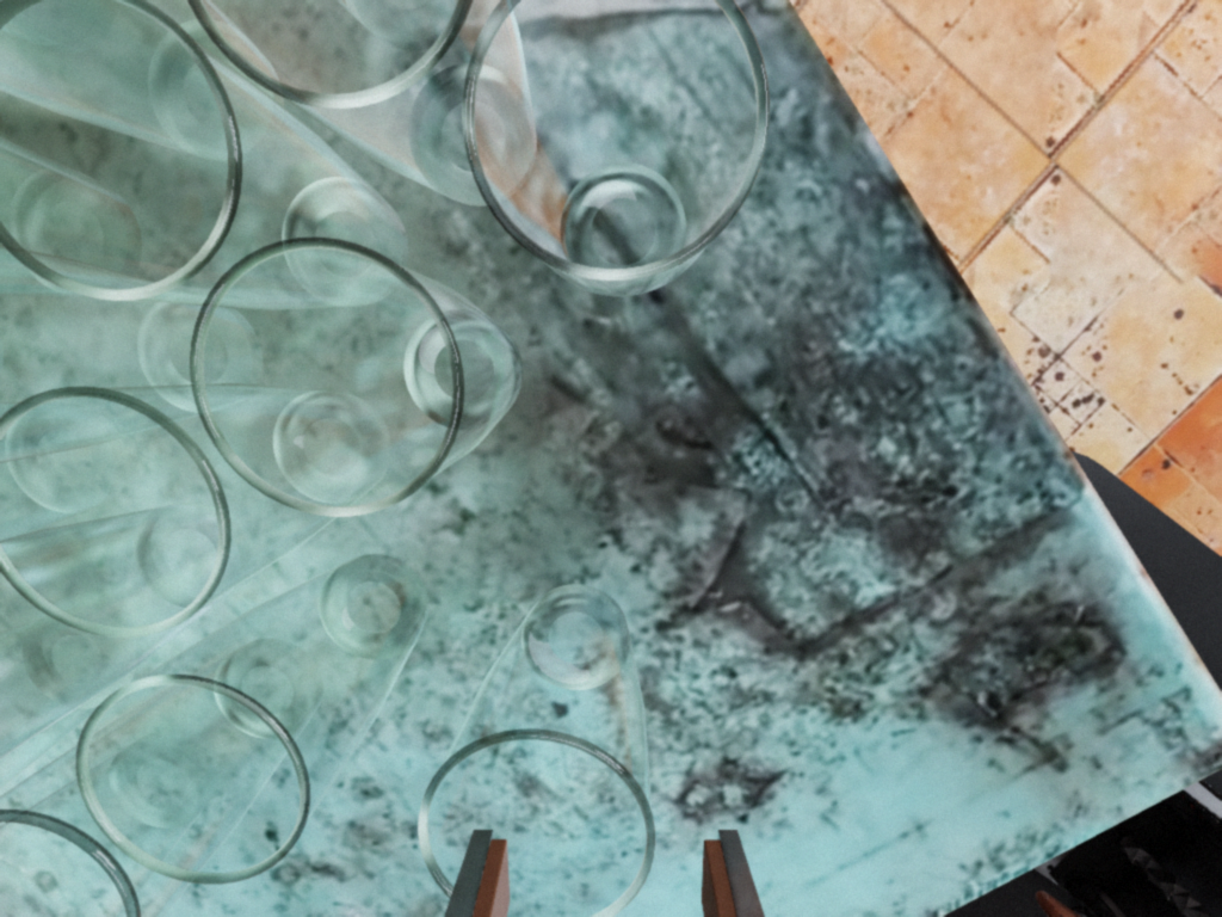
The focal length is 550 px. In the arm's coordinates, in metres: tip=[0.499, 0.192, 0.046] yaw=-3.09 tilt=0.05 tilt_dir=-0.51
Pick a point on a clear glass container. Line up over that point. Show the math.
Clear glass container: at (296, 313)
Where the gripper would land: (610, 767)
Gap right in the picture ≈ -0.085 m
Gap up in the picture ≈ 0.111 m
Picture right, in the arm's axes = (cos(yaw), sin(yaw)) = (cos(-3.09), sin(-3.09)) = (-0.999, -0.052)
Picture up, in the arm's axes = (-sin(yaw), cos(yaw)) = (0.052, -0.999)
Move = gap right * picture right + gap up * picture up = -0.085 * (-0.999, -0.052) + 0.111 * (0.052, -0.999) = (0.091, -0.106) m
Target = tip + move = (0.499, 0.192) + (0.091, -0.106) = (0.590, 0.086) m
Length of the move = sqrt(0.091^2 + (-0.106)^2) = 0.140 m
Already lined up (within 0.02 m)? 0.140 >= 0.02, so no
